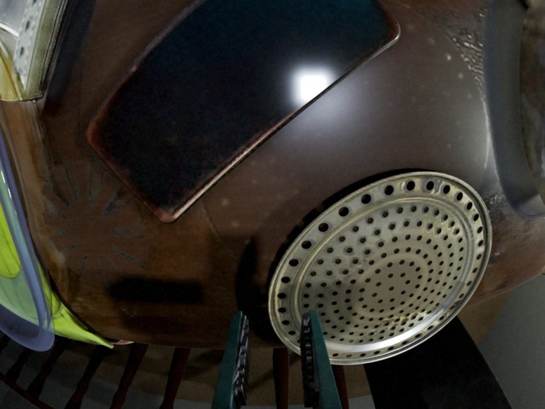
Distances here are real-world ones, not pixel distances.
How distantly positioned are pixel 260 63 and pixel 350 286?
139mm

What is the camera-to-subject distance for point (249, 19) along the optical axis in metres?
0.085

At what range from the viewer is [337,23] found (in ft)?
0.281

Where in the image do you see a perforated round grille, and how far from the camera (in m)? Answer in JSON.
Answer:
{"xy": [431, 197], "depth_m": 0.122}

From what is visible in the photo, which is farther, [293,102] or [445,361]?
[445,361]

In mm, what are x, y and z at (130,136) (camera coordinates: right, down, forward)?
(-69, -33, 105)

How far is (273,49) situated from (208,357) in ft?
5.678

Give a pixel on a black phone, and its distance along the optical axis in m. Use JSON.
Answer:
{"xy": [254, 59], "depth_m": 0.093}

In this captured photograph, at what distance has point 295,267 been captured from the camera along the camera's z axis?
13.8 cm

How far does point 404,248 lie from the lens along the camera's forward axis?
14.0 cm

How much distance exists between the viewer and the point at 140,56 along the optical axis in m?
0.090

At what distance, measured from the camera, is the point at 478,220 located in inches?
5.05

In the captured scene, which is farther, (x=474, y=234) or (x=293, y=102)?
(x=474, y=234)

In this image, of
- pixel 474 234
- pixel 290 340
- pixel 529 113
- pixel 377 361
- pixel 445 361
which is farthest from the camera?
pixel 377 361

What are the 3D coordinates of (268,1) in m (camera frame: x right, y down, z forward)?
(-0.002, -0.087, 0.082)

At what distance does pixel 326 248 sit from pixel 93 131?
14.4 cm

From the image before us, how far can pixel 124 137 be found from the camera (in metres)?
0.105

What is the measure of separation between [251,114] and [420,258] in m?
0.137

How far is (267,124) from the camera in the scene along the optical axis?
10.4cm
